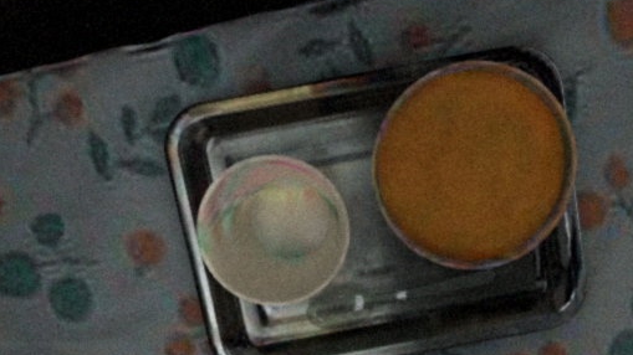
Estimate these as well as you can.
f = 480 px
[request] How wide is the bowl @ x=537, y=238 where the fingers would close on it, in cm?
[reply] A gripper closing on the bowl @ x=537, y=238 needs an opening of about 11.8 centimetres.
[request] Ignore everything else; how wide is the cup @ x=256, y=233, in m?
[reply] The true width of the cup @ x=256, y=233 is 0.077 metres.
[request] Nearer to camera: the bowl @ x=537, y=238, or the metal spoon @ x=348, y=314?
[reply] Between the metal spoon @ x=348, y=314 and the bowl @ x=537, y=238, the nearer to the camera turns out to be the bowl.
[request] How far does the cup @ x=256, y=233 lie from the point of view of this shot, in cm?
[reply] The distance between the lens and the cup @ x=256, y=233 is 31.9 centimetres.
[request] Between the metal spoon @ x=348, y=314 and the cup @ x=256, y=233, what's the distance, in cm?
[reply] The metal spoon @ x=348, y=314 and the cup @ x=256, y=233 sit about 8.4 centimetres from each other.
